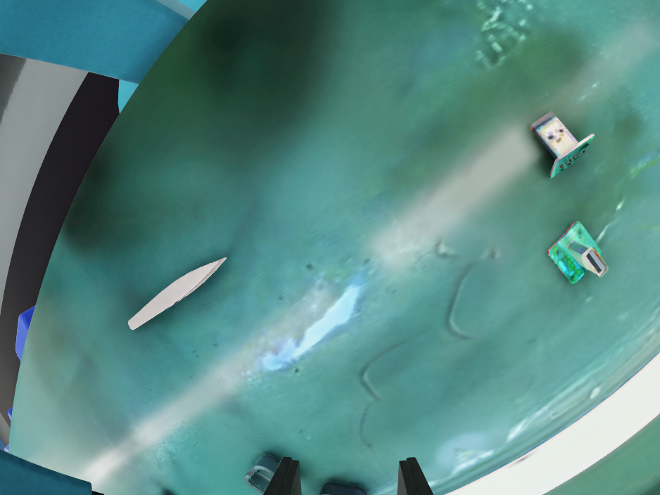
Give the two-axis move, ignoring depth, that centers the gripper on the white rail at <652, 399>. right 18 cm, up 1 cm
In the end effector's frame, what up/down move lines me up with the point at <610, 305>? up 7 cm
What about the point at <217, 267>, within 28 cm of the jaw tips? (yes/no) yes
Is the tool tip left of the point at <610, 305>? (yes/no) yes
